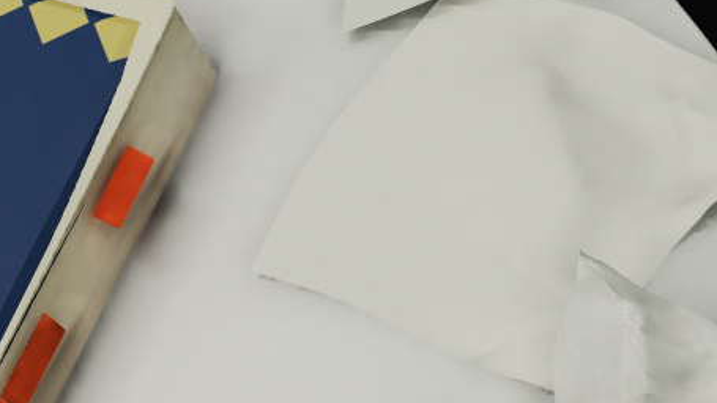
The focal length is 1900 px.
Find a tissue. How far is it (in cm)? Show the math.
Location: (539, 139)
Edges: (348, 106), (674, 246)
Size in the image = √((674 - 348)² + (246 - 106)²) = 355 px
Actual size ≈ 11.9 cm
Distance = focal length × actual size / size in the image = 1900 × 11.9 / 355 = 63.7 cm
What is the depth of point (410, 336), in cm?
59.6
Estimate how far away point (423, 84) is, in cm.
63.2
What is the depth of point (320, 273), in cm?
61.1
